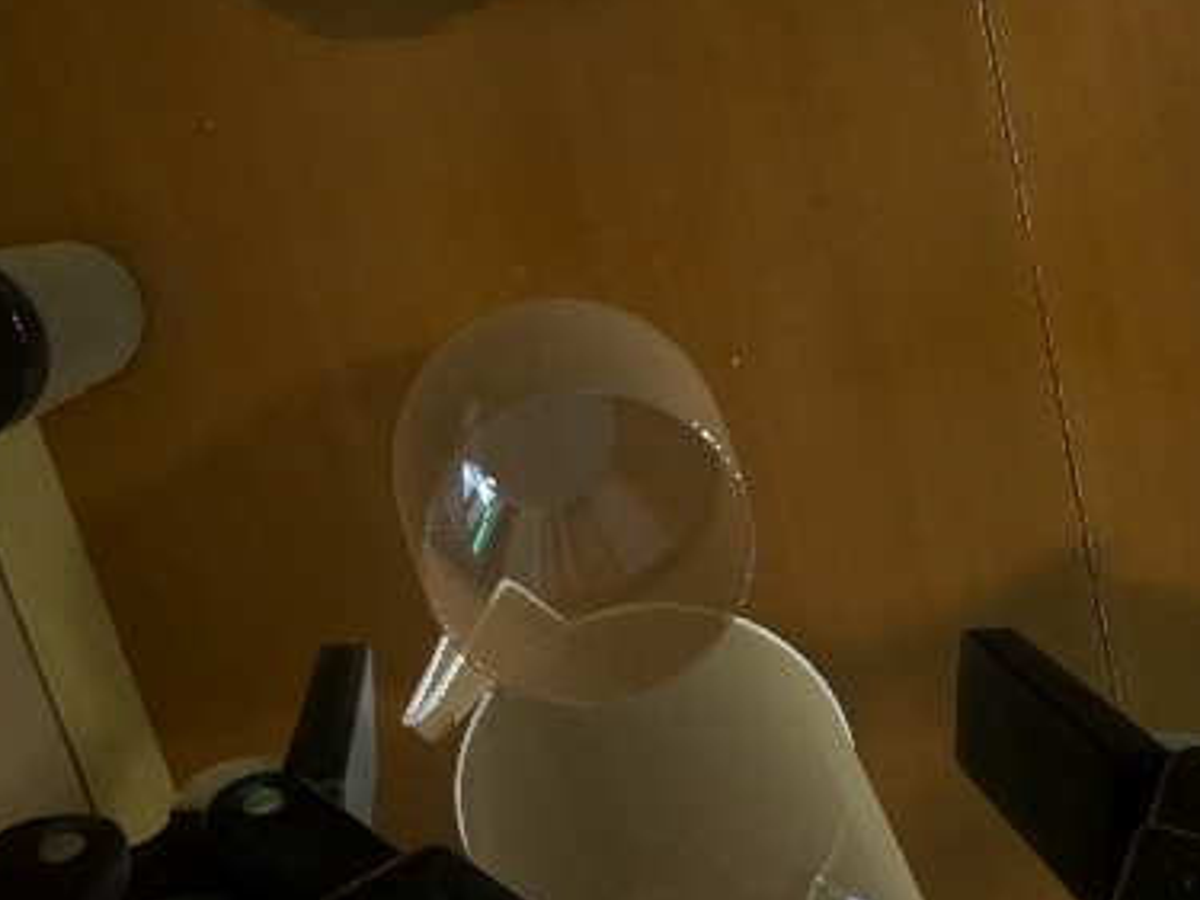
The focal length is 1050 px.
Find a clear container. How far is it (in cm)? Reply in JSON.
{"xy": [564, 482], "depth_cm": 31.7}
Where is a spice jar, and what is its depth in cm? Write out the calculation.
Location: (113, 321)
Endpoints: (38, 243), (93, 384)
Span in pixels = √((93 − 38)² + (384 − 243)²) = 151 px
Actual span ≈ 4.0 cm
Depth = focal length × actual span / span in pixels = 1050 × 4.0 / 151 = 27.8 cm
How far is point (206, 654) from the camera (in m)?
0.335
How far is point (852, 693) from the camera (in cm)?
33.8
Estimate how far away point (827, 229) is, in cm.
31.0
